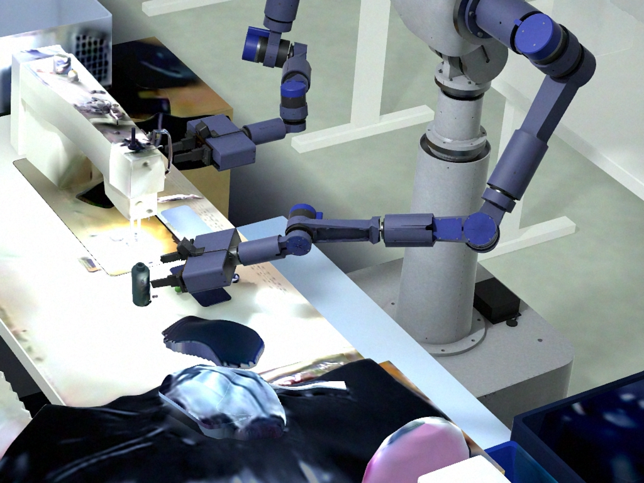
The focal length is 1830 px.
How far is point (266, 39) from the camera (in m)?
4.156
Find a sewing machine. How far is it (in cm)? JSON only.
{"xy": [55, 129], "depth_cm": 388.6}
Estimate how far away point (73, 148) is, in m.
3.912
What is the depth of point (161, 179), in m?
3.669
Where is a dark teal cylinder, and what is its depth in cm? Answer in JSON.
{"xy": [141, 283], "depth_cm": 357.9}
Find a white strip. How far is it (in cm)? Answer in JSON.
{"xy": [337, 385], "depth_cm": 339.1}
